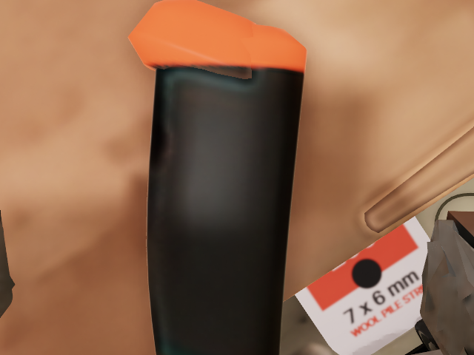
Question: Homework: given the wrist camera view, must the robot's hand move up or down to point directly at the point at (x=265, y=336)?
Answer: down

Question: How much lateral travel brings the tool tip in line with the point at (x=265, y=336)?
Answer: 0.9 centimeters right

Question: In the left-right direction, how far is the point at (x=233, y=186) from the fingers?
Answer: 0.2 centimeters right

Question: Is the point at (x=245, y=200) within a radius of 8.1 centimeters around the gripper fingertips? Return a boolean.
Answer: true

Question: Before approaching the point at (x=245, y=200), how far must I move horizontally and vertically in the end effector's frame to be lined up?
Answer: 0.5 centimeters right and 1.1 centimeters down

